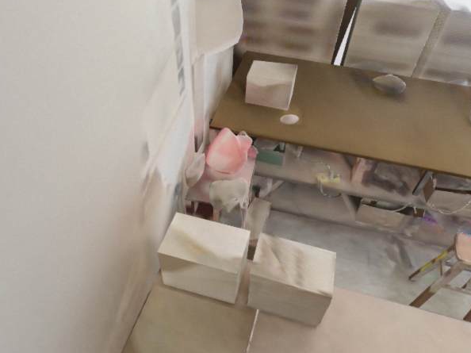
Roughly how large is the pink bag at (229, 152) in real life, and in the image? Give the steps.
Physical span ≈ 24.7 cm
Edges: (209, 145), (247, 159)
Apparent span = √((247 - 209)² + (159 - 145)²) = 40 px
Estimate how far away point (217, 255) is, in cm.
150.8
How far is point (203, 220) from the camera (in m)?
1.61
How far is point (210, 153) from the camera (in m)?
2.14
